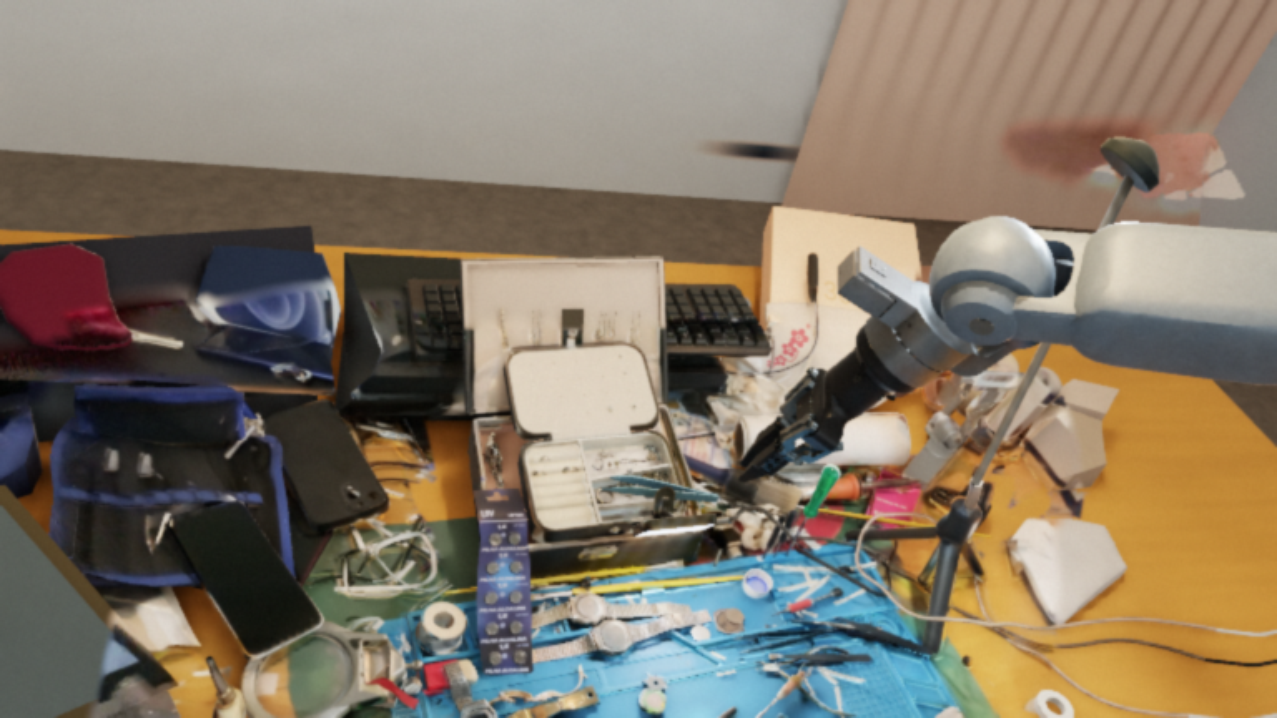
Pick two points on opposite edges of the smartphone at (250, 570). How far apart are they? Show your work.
Real size ≈ 7.3 cm
Edge pixels: (207, 597), (277, 554)
Apparent size = √((277 - 207)² + (597 - 554)²) = 82 px
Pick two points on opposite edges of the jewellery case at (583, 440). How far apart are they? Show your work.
Real size ≈ 14.1 cm
Edge pixels: (520, 450), (650, 430)
Apparent size = √((650 - 520)² + (450 - 430)²) = 132 px
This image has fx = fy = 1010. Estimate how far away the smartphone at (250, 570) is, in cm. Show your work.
Depth = focal length · real size / apparent size = 1010 · 7.3 / 82 = 89.9 cm
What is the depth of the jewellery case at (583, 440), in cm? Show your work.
Depth = focal length · real size / apparent size = 1010 · 14.1 / 132 = 107.9 cm
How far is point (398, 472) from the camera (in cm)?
110.2
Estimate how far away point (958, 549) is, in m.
1.069
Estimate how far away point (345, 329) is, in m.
1.260
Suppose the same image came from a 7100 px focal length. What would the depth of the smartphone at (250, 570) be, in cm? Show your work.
Depth = focal length · real size / apparent size = 7100 · 7.3 / 82 = 632.1 cm
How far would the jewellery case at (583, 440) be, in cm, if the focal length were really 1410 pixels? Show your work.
Depth = focal length · real size / apparent size = 1410 · 14.1 / 132 = 150.6 cm
